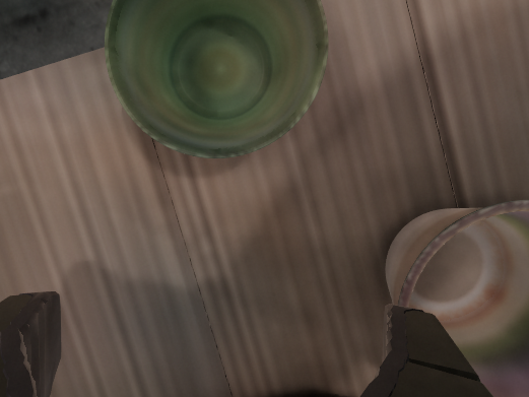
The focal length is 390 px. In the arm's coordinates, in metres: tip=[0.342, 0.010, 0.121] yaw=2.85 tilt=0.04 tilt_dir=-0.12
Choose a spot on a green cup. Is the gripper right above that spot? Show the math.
Green cup: pixel (201, 38)
Going straight down, the gripper lands at: (220, 239)
Gap right in the image ≈ -0.010 m
Gap up in the image ≈ 0.109 m
Image right, in the arm's axes = (cos(yaw), sin(yaw)) = (cos(2.85), sin(2.85)) = (-0.958, 0.287)
Image up, in the arm's axes = (-sin(yaw), cos(yaw)) = (-0.287, -0.958)
Move = gap right × image right + gap up × image up = -0.010 × (-0.958, 0.287) + 0.109 × (-0.287, -0.958) = (-0.022, -0.107) m
Goal = tip + move = (0.342, 0.010) + (-0.022, -0.107) = (0.320, -0.097) m
Length of the move = √((-0.022)² + (-0.107)²) = 0.109 m
Lined up (within 0.02 m)? 0.109 ≥ 0.02, so no
